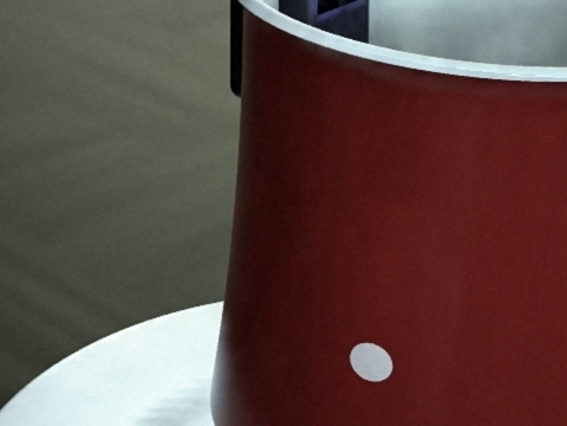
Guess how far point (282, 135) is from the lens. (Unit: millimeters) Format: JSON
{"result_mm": 278}
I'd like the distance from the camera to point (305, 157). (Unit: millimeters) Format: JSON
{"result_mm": 274}
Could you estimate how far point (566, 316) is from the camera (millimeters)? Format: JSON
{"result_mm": 274}
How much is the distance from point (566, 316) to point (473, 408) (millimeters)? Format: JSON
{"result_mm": 23}
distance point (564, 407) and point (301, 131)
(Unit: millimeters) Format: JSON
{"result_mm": 66}
